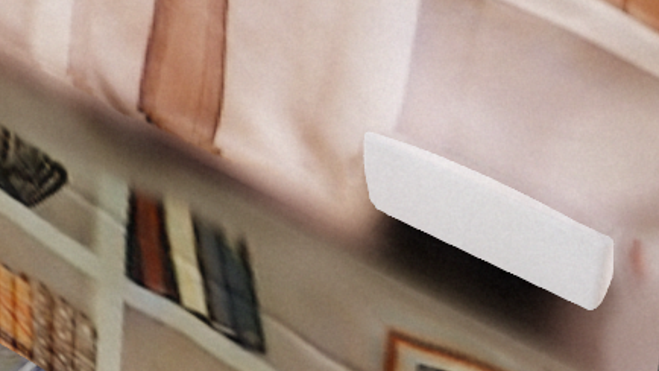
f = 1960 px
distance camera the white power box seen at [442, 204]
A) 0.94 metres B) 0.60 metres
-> A) 0.94 metres
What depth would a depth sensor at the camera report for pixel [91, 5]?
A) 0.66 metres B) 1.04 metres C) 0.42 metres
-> B) 1.04 metres
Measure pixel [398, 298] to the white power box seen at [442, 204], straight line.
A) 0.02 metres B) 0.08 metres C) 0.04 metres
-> B) 0.08 metres
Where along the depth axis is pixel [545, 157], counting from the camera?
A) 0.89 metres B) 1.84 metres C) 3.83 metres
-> A) 0.89 metres
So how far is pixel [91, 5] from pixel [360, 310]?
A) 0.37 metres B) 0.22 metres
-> B) 0.22 metres
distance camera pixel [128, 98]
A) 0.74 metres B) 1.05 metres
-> B) 1.05 metres
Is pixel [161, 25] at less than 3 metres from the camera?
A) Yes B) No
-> A) Yes
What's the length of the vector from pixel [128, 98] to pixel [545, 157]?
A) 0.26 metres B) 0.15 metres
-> A) 0.26 metres
